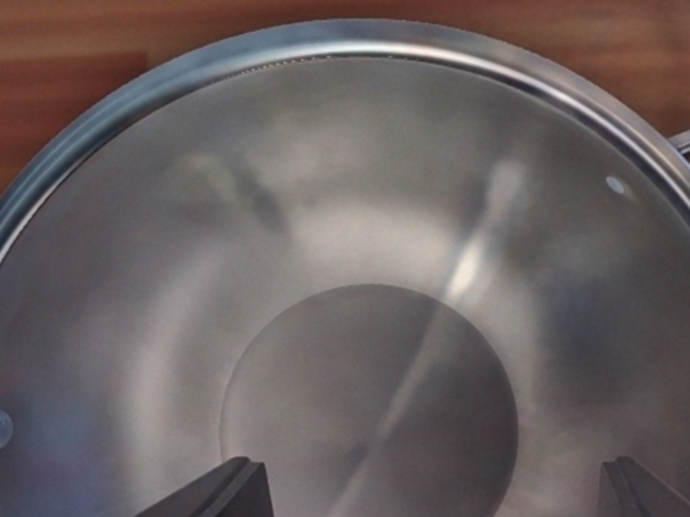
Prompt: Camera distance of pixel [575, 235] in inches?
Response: 7.0 in

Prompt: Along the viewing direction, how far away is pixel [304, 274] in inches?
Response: 7.5 in

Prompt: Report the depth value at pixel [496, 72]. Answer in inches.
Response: 6.3 in

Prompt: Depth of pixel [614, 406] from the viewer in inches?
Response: 7.2 in

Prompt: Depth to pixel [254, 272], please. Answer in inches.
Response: 7.5 in

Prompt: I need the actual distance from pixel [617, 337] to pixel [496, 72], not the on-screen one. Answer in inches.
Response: 1.6 in

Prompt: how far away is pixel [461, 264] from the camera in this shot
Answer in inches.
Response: 7.4 in

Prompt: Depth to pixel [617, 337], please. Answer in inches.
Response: 7.1 in

